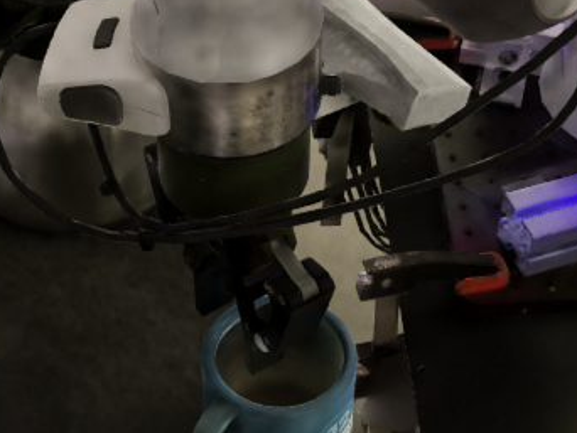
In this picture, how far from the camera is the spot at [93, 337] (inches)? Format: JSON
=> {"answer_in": 39.0}
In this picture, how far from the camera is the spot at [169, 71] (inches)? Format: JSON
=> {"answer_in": 28.0}
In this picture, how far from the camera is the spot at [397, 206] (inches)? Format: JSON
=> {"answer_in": 48.6}
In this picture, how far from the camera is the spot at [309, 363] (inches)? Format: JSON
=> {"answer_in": 36.8}
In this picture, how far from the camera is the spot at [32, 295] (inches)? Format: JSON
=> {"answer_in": 39.9}
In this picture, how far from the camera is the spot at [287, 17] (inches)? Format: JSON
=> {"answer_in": 27.6}
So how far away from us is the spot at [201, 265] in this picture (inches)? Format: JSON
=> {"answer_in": 34.8}
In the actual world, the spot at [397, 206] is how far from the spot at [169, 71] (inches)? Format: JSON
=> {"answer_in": 21.3}
